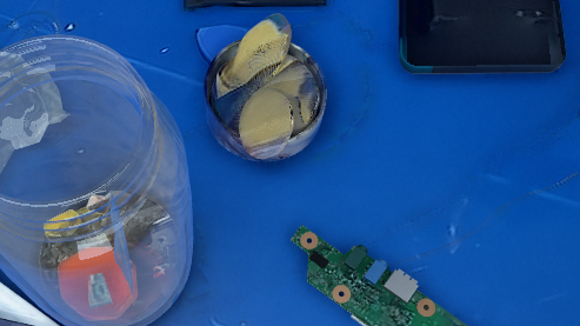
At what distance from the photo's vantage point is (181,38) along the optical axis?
42.4 cm

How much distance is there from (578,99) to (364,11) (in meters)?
0.121

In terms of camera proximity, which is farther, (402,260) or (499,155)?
(499,155)

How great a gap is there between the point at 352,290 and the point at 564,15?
20.0cm

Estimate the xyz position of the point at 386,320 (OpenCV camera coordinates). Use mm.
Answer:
(43, 71, 361)

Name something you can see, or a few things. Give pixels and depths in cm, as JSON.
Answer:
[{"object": "round shallow container", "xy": [267, 98], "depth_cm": 38.1}, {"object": "clear jar", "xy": [30, 171], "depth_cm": 32.8}, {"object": "small green circuit board", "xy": [385, 317], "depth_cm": 36.2}]

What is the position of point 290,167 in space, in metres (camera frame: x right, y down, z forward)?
(0.000, 0.002, 0.395)

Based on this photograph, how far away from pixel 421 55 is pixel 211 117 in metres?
0.120

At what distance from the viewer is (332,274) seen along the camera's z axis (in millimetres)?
369

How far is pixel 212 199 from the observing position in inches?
15.18

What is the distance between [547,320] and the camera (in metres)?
0.370

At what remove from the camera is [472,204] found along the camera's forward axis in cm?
39.3

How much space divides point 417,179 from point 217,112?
0.340 ft

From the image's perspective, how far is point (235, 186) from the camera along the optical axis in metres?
0.389

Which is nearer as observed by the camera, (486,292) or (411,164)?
(486,292)

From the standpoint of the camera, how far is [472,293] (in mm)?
373

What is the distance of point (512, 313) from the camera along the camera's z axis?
37.0cm

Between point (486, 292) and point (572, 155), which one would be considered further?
point (572, 155)
